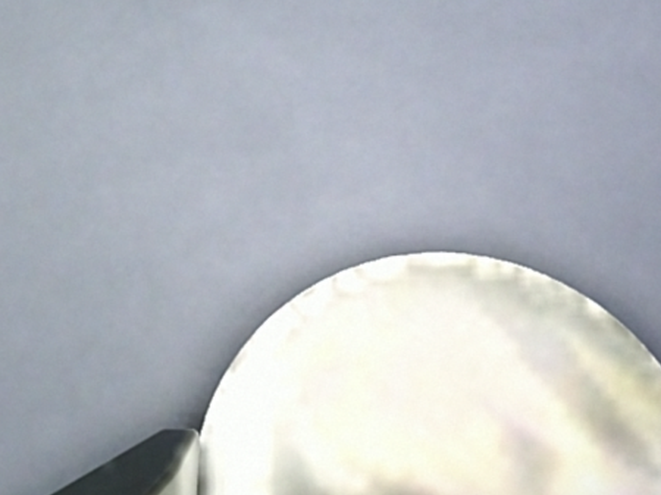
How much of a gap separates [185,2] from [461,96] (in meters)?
0.047

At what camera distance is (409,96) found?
0.488ft

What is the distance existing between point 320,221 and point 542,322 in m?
0.038

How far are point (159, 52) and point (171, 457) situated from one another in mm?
78

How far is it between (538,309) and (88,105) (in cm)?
7.6

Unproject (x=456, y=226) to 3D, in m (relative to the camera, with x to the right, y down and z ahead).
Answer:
(0.018, -0.003, 0.138)

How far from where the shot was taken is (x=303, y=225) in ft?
0.453

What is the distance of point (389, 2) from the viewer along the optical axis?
0.157 m

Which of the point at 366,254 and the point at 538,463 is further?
the point at 366,254

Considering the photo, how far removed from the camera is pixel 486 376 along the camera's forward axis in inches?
4.34

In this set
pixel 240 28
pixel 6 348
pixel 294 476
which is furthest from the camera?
pixel 240 28

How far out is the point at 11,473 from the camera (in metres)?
0.121

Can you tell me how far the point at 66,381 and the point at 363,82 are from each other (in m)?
0.063

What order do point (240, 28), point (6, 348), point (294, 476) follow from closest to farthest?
1. point (294, 476)
2. point (6, 348)
3. point (240, 28)

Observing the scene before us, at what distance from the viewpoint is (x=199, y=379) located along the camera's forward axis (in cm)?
12.7

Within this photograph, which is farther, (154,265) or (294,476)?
(154,265)

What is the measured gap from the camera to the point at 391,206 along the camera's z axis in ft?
0.458

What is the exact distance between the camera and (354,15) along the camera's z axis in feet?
0.512

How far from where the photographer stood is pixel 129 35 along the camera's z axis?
0.506 feet

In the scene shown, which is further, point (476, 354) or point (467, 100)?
point (467, 100)

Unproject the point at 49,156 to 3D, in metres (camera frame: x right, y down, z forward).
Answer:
(-0.042, -0.014, 0.143)

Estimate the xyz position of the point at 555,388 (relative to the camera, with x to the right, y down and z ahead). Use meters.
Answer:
(0.025, 0.016, 0.110)

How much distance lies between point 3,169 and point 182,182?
0.088 ft
